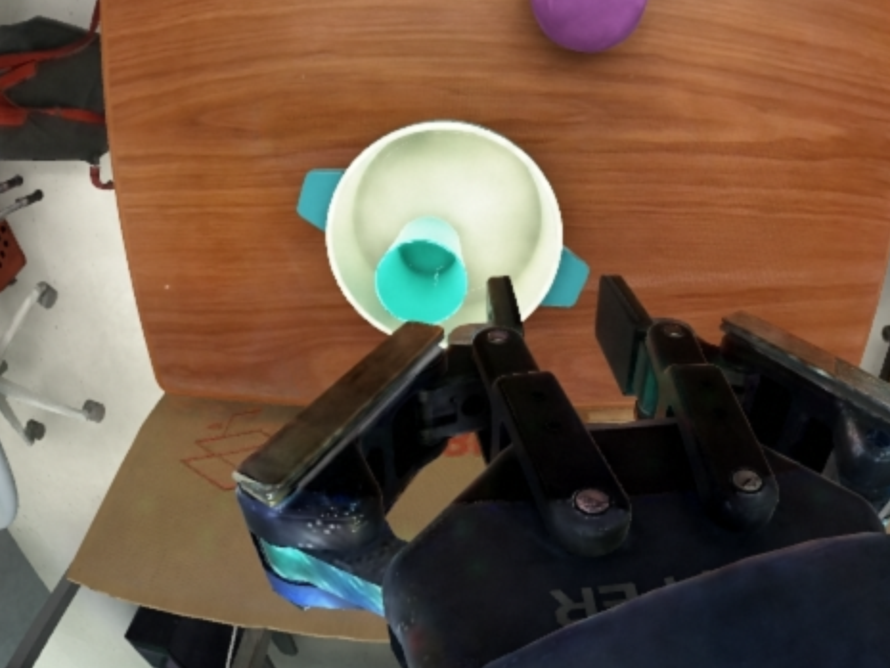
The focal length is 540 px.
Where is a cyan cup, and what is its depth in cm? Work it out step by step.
Pixel: (433, 251)
Opposite edges: (377, 269), (465, 269)
Span in the image = 465 - 377 = 88 px
Physical span ~ 5.1 cm
Distance = focal length * physical span / span in the image = 540 * 5.1 / 88 = 31.3 cm
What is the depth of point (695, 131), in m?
0.313
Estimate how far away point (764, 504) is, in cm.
6.5
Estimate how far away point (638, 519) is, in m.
0.073
